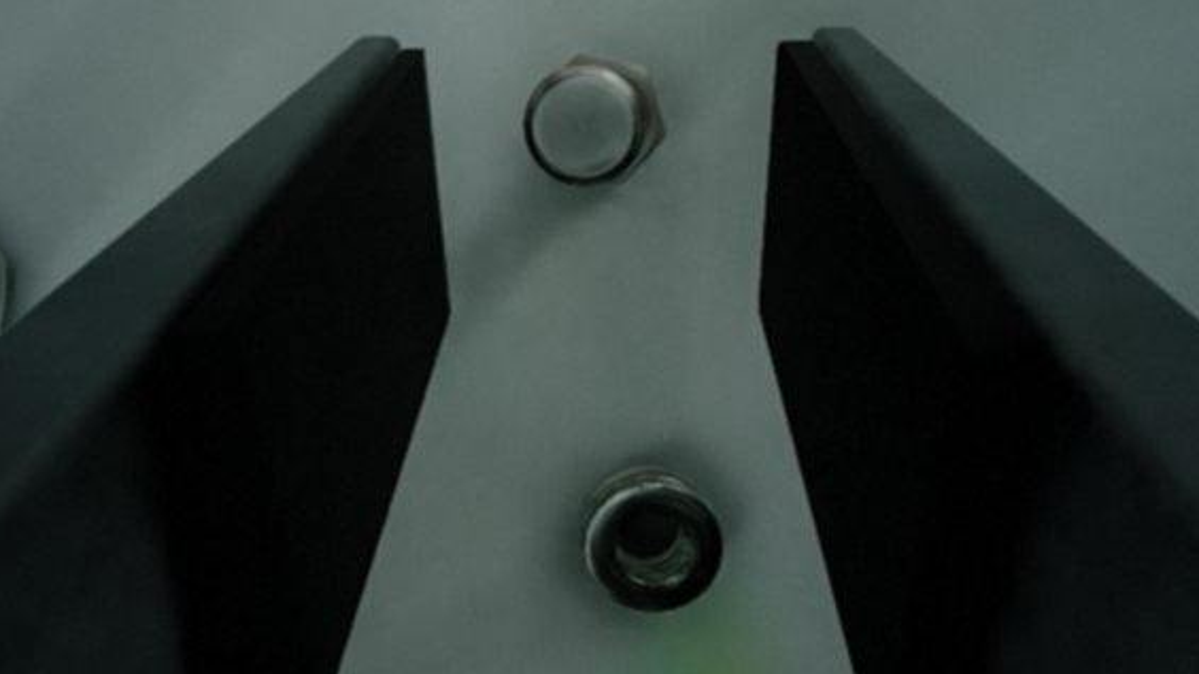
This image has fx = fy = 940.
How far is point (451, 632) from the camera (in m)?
0.147
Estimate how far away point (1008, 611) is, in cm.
4.2
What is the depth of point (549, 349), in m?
0.139
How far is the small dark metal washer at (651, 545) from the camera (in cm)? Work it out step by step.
Physical span ≈ 1.9 cm
Edge pixels: (585, 545), (722, 545)
Span in pixels = 722 - 585 = 137 px
Depth = focal length * physical span / span in pixels = 940 * 1.9 / 137 = 13.0 cm
